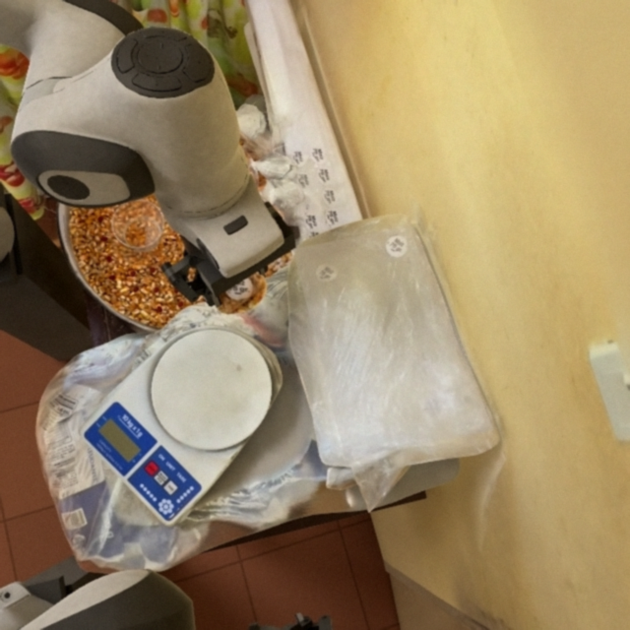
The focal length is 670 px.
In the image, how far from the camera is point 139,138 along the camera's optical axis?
1.619 feet

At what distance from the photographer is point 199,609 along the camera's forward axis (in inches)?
65.86

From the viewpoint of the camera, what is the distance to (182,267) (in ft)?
2.229

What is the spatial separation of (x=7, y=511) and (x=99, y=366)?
0.975 m

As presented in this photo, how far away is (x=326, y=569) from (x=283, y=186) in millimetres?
1130

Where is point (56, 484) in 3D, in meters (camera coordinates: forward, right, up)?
(0.853, -0.330, -0.217)

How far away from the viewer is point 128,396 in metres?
0.795

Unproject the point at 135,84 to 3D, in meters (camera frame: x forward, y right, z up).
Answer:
(0.463, -0.125, 0.160)

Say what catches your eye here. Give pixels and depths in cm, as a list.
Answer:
- round metal bowl (62, 224): 97.8 cm
- clear plastic bag (387, 360): 79.7 cm
- clear plastic cup (127, 217): 102.5 cm

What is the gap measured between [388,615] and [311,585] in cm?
21.3

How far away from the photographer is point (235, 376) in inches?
31.13

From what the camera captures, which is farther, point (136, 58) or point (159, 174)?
point (159, 174)

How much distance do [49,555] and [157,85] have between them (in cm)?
152.5

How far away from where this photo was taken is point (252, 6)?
3.508 ft

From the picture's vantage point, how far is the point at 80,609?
0.416 meters

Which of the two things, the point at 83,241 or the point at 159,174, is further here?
the point at 83,241

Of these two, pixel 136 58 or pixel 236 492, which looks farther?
pixel 236 492

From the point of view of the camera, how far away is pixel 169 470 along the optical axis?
785 millimetres
